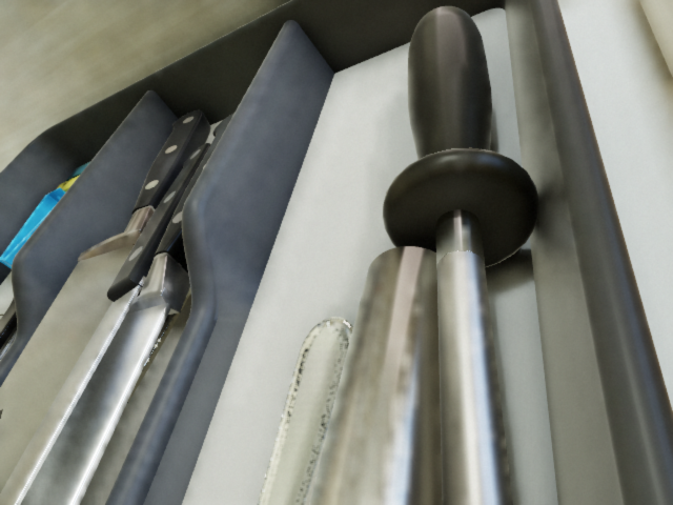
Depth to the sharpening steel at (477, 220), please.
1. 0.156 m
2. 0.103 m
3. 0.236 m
2
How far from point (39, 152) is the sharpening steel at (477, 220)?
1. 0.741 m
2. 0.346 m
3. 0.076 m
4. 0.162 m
2
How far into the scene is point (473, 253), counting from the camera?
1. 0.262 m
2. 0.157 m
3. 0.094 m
3
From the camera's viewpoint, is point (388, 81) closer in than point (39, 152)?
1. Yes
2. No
1
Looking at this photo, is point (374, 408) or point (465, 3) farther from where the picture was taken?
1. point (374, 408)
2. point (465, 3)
2
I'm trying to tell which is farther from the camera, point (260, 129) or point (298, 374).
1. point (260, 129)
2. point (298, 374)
1
